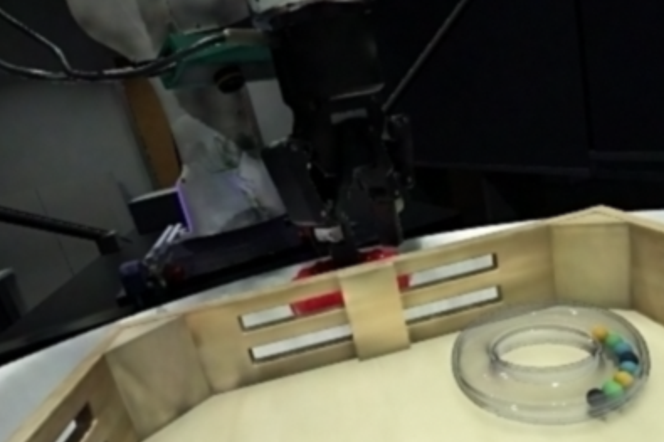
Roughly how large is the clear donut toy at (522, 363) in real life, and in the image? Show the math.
Physical size ≈ 7.8 cm
Edge pixels: (452, 363), (650, 363)
Apparent size = 650 - 452 = 198 px
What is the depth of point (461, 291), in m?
0.269
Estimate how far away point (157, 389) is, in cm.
23.9
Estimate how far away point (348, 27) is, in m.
0.307
